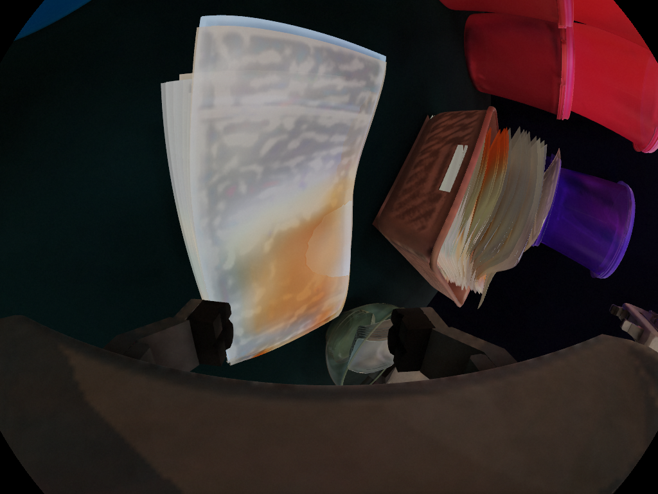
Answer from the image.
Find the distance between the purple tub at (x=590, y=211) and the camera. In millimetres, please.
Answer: 296 mm
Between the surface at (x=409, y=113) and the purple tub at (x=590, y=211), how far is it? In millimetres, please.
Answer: 390 mm
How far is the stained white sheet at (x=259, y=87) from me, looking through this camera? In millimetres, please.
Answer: 83 mm
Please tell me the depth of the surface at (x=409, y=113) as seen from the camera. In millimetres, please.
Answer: 269 mm
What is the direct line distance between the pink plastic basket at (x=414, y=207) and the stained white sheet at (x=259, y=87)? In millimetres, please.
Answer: 202 mm
